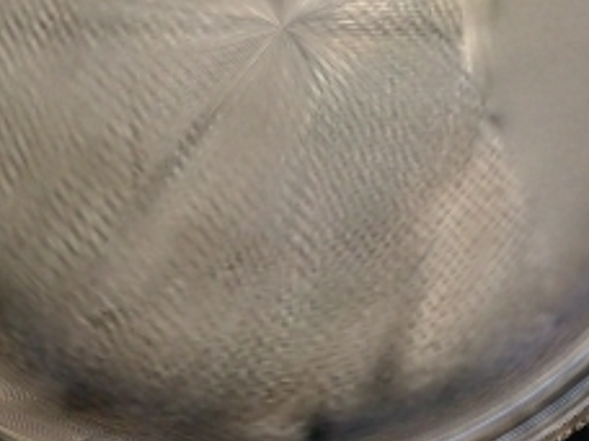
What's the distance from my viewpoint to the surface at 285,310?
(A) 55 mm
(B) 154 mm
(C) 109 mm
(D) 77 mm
(B) 154 mm

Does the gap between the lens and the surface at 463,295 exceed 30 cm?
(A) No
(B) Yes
(A) No

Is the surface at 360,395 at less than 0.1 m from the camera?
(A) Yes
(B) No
(B) No

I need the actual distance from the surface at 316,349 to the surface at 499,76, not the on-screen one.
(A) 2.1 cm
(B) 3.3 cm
(B) 3.3 cm

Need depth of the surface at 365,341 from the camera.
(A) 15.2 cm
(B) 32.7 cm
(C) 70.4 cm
(A) 15.2 cm

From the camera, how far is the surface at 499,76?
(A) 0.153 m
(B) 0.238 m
(A) 0.153 m

